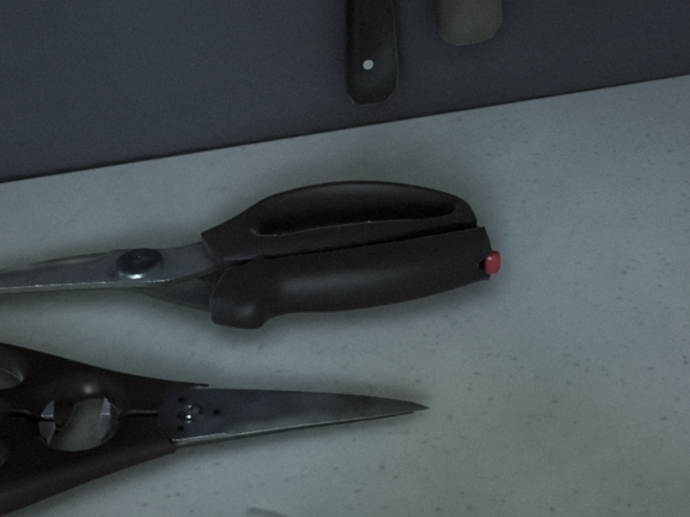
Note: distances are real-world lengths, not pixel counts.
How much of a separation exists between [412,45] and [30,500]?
29.0 cm

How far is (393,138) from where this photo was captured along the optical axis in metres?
0.556

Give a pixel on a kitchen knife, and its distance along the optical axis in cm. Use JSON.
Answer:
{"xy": [380, 48], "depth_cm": 52.5}

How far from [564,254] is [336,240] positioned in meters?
0.097

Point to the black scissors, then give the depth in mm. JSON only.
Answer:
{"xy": [445, 251], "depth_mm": 440}

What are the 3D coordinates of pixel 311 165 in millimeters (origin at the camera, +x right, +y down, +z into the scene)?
(-15, -43, 538)

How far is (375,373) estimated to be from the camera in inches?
16.56

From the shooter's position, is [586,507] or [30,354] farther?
[30,354]

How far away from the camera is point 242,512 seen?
0.369 meters

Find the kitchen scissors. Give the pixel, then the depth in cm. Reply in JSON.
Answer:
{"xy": [43, 383], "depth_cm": 40.4}

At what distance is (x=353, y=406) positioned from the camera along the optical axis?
399 millimetres

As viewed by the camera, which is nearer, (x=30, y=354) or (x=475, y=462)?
(x=475, y=462)

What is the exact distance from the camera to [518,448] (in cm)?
38.8

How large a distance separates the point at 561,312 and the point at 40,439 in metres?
0.198

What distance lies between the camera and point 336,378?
419mm

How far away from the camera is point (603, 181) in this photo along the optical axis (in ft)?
1.707

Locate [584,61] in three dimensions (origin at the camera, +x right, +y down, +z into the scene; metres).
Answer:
(0.121, -0.099, 0.584)

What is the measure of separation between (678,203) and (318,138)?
0.170 meters

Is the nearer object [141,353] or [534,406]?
[534,406]

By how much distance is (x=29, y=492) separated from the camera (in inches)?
14.44
